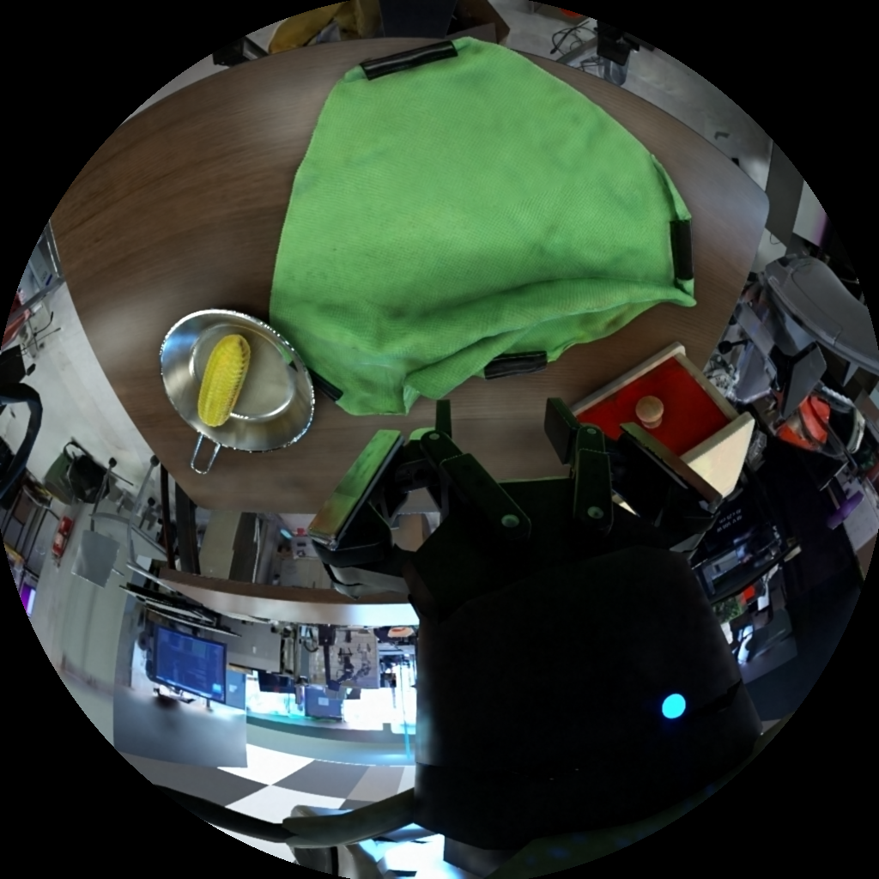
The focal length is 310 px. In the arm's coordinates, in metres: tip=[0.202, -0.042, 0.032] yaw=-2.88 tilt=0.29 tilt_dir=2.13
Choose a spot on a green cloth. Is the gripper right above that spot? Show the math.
Green cloth: at (381, 272)
Spot straight below the gripper: (477, 352)
Offset right in the image ≈ -0.060 m
Offset up in the image ≈ 0.065 m
Image right, in the arm's axes = (cos(yaw), sin(yaw)) = (cos(-2.88), sin(-2.88)) = (-0.966, -0.259)
Image up, in the arm's axes = (-sin(yaw), cos(yaw)) = (0.259, -0.966)
Move = offset right · image right + offset up · image up = -0.060 · (-0.966, -0.259) + 0.065 · (0.259, -0.966) = (0.075, -0.047) m
New position = tip + move = (0.202, -0.042) + (0.075, -0.047) = (0.277, -0.089) m
Length of the move = √(0.075² + (-0.047)²) = 0.089 m
Lined up (within 0.02 m)? 0.089 ≥ 0.02, so no
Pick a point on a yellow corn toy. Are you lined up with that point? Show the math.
Yellow corn toy: at (218, 390)
Spot straight below the gripper: (477, 352)
Offset right in the image ≈ -0.186 m
Offset up in the image ≈ 0.019 m (measured parallel to the ground, though from here the point appears below the landing spot)
Image right, in the arm's axes = (cos(yaw), sin(yaw)) = (cos(-2.88), sin(-2.88)) = (-0.966, -0.259)
Image up, in the arm's axes = (-sin(yaw), cos(yaw)) = (0.259, -0.966)
Move = offset right · image right + offset up · image up = -0.186 · (-0.966, -0.259) + 0.019 · (0.259, -0.966) = (0.185, 0.030) m
New position = tip + move = (0.202, -0.042) + (0.185, 0.030) = (0.387, -0.012) m
Length of the move = √(0.185² + 0.030²) = 0.187 m
Lined up (within 0.02 m)? 0.187 ≥ 0.02, so no
